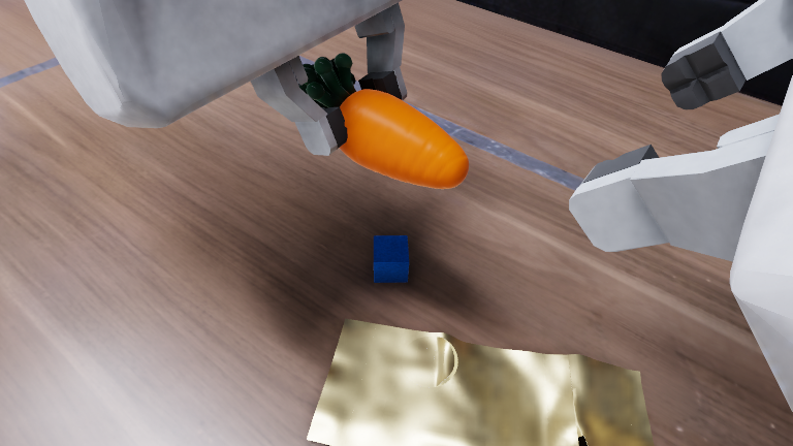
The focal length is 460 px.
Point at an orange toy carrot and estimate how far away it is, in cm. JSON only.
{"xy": [373, 118], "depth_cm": 21.0}
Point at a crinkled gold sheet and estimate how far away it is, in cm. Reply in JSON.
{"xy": [418, 364], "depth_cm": 29.1}
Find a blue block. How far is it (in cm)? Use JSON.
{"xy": [391, 252], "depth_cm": 32.6}
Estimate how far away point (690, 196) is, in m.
0.083
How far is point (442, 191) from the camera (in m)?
0.405
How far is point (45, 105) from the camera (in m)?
0.475
